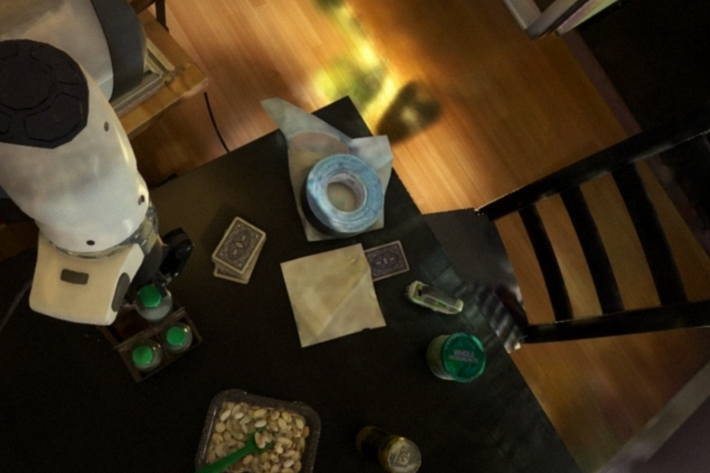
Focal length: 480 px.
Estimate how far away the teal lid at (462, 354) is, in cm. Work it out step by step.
Actual size: about 8.7 cm
Edge pixels: (462, 332), (462, 381)
Size in the image = 381 - 332 = 49 px
Depth = focal length * actual size / size in the image = 480 * 8.7 / 49 = 85.2 cm
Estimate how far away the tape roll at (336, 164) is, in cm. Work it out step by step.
Actual size: about 16.0 cm
Edge pixels: (312, 226), (370, 167)
Size in the image = sqrt((370 - 312)^2 + (226 - 167)^2) = 83 px
Depth = focal length * actual size / size in the image = 480 * 16.0 / 83 = 92.5 cm
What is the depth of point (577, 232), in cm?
115.6
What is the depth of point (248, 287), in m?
0.872
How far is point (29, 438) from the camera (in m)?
0.745
